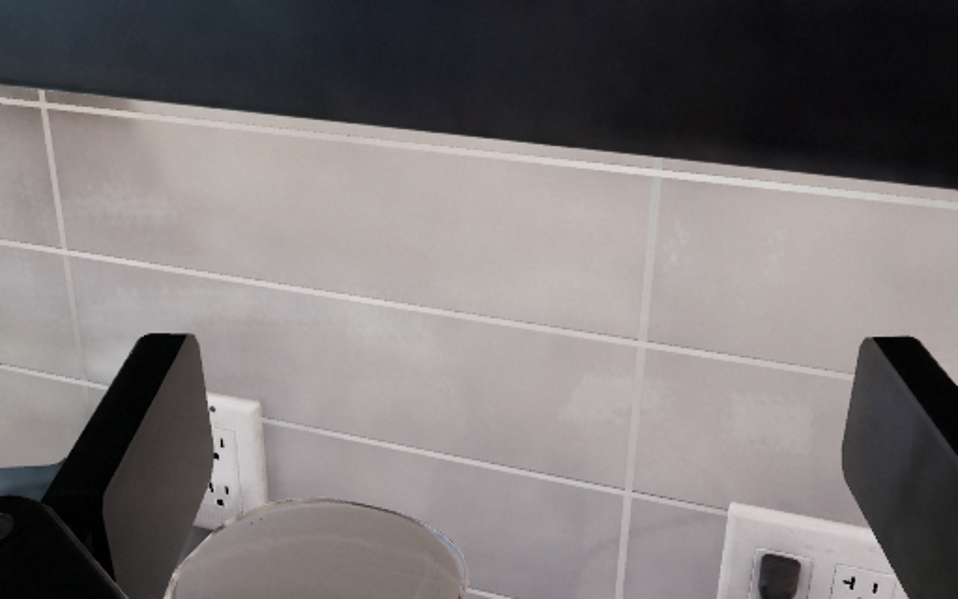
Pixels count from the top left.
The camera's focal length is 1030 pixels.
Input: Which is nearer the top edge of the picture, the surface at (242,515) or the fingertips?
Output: The fingertips
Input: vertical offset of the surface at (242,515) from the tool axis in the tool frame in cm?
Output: 28.2 cm down
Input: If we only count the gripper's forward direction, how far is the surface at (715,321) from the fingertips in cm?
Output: Around 38.4 cm
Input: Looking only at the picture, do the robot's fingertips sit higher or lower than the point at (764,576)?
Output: Higher
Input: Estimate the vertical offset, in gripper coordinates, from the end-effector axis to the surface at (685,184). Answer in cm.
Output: 11.8 cm down
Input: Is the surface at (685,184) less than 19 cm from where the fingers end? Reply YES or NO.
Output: NO
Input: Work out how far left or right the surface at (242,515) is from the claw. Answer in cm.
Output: 13.6 cm left
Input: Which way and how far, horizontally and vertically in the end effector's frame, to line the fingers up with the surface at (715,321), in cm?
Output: 12.7 cm right; 19.5 cm down
